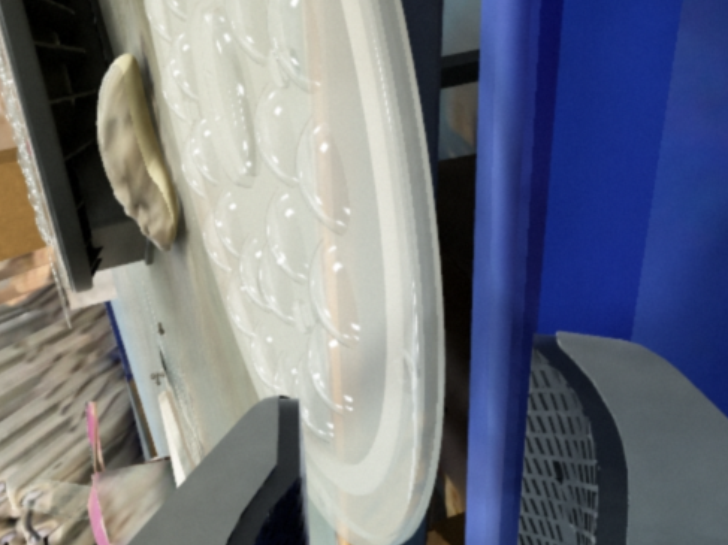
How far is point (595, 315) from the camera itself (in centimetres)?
16.3

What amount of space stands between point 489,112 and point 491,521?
0.283 ft

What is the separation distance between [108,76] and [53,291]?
5.266ft

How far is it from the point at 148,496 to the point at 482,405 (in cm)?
67.7

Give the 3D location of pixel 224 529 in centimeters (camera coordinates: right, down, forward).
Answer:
(-1.4, 2.6, 10.2)

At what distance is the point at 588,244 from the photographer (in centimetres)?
15.3

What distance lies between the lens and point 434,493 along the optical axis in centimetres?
123.6

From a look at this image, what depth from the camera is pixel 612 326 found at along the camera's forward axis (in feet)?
0.54

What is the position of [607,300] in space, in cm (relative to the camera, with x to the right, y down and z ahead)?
(4.0, 0.5, 16.2)

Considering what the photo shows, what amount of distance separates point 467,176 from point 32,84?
817 millimetres

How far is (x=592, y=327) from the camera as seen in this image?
164mm

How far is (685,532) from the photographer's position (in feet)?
0.26

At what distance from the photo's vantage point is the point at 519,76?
0.450ft

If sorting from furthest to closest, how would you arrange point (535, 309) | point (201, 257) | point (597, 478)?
point (201, 257), point (535, 309), point (597, 478)

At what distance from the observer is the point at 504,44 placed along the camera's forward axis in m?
0.14

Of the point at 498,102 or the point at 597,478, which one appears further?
the point at 498,102

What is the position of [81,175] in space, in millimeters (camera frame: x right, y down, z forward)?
(-128, -44, 449)

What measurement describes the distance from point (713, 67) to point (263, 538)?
0.306ft

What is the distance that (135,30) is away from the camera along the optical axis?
1.212 feet

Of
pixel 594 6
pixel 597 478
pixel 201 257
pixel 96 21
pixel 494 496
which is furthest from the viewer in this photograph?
pixel 96 21

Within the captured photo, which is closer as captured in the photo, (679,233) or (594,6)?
(594,6)

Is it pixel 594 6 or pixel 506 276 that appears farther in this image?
pixel 506 276
